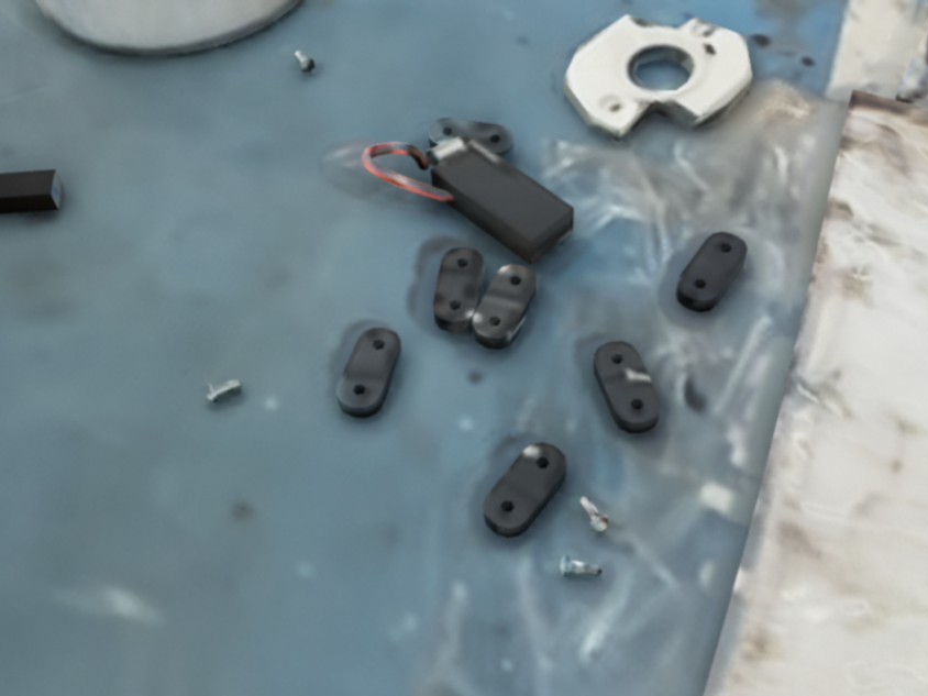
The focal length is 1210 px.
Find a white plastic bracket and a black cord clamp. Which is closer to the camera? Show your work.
White plastic bracket: pixel (717, 91), depth: about 29.7 cm
Black cord clamp: pixel (708, 275), depth: about 26.5 cm
Depths: 26.5 < 29.7
Closer: black cord clamp
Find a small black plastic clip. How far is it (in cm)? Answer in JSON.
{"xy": [374, 360], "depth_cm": 25.7}
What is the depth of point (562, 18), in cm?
32.1
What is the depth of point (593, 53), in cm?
30.6
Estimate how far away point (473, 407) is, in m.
0.254
